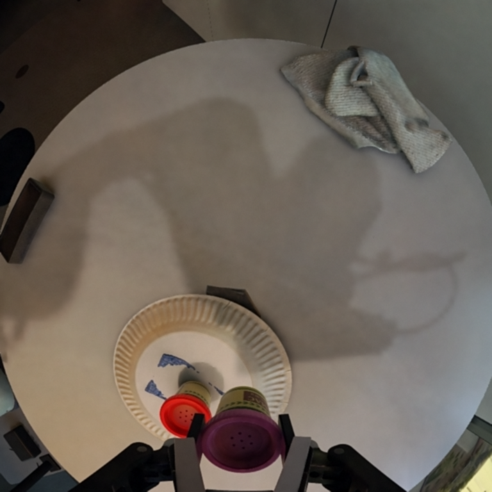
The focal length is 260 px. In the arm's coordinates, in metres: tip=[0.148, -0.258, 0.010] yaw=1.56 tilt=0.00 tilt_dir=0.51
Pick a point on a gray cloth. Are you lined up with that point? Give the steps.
Gray cloth: pixel (379, 107)
Spot straight below the gripper: (242, 404)
Offset right in the image ≈ 0.173 m
Offset up in the image ≈ 0.309 m
Image right, in the arm's axes = (cos(yaw), sin(yaw)) = (cos(1.56), sin(1.56)) = (0.011, 1.000)
Image up, in the arm's axes = (-sin(yaw), cos(yaw)) = (-1.000, 0.011)
Move = offset right × image right + offset up × image up = 0.173 × (0.011, 1.000) + 0.309 × (-1.000, 0.011) = (-0.307, 0.176) m
New position = tip + move = (0.148, -0.258) + (-0.307, 0.176) = (-0.159, -0.082) m
Distance to move = √((-0.307)² + 0.176²) = 0.354 m
Lined up (within 0.02 m)? 0.354 ≥ 0.02, so no
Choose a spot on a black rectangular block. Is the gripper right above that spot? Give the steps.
Black rectangular block: pixel (16, 226)
Spot straight below the gripper: (242, 404)
Offset right in the image ≈ -0.330 m
Offset up in the image ≈ 0.160 m
Image right, in the arm's axes = (cos(yaw), sin(yaw)) = (cos(1.56), sin(1.56)) = (0.011, 1.000)
Image up, in the arm's axes = (-sin(yaw), cos(yaw)) = (-1.000, 0.011)
Move = offset right × image right + offset up × image up = -0.330 × (0.011, 1.000) + 0.160 × (-1.000, 0.011) = (-0.164, -0.328) m
New position = tip + move = (0.148, -0.258) + (-0.164, -0.328) = (-0.016, -0.586) m
Distance to move = √((-0.164)² + (-0.328)²) = 0.367 m
Lined up (within 0.02 m)? 0.367 ≥ 0.02, so no
